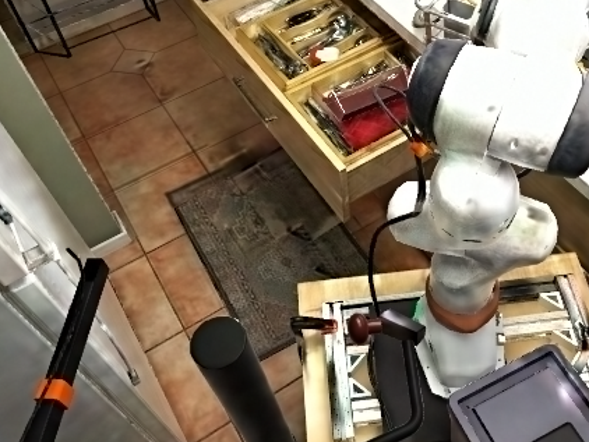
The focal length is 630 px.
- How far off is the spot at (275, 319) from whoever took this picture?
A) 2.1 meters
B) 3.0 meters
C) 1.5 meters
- A)
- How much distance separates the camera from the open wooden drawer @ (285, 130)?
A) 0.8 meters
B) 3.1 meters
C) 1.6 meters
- C)
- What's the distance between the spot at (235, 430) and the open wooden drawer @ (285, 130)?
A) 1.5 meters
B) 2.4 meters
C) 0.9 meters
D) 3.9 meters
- C)
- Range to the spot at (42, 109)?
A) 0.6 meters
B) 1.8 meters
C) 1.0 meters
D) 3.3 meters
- B)
